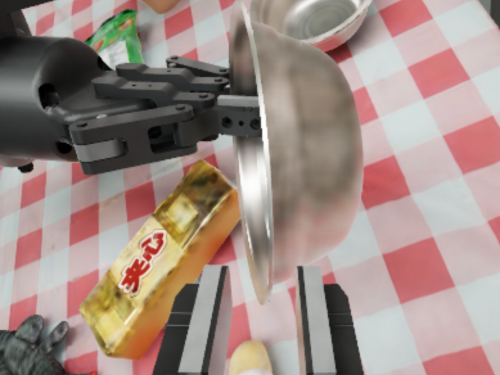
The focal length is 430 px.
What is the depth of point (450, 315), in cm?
30.0
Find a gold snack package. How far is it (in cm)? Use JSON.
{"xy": [163, 266], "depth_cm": 35.7}
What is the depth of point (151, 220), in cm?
38.1
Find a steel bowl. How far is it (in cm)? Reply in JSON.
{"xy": [283, 180], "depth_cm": 14.4}
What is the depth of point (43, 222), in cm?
50.5
